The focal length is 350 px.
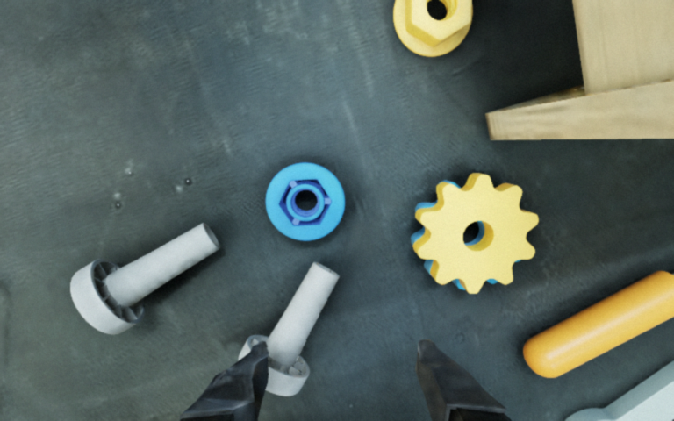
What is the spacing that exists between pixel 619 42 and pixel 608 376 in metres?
0.18

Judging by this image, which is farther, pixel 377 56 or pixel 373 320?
pixel 373 320

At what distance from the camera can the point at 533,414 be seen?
19.1 cm

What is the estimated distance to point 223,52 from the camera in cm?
15.0

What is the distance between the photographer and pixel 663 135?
0.255ft

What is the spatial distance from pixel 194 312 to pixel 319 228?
7.9cm

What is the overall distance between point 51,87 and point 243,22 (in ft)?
0.29

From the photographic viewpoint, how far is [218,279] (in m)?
0.17

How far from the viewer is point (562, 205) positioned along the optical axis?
16.9cm

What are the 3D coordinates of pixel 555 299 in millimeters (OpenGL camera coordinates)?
(112, -46, -178)

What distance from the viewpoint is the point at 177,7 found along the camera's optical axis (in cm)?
14.6

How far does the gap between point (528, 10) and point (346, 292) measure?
0.15 metres

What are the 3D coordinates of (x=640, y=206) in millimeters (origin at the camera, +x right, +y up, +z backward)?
(149, 2, -170)

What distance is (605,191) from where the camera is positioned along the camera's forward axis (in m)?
0.17

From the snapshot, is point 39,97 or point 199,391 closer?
point 39,97

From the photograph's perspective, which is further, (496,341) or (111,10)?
(496,341)

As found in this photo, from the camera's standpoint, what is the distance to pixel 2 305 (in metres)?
0.17
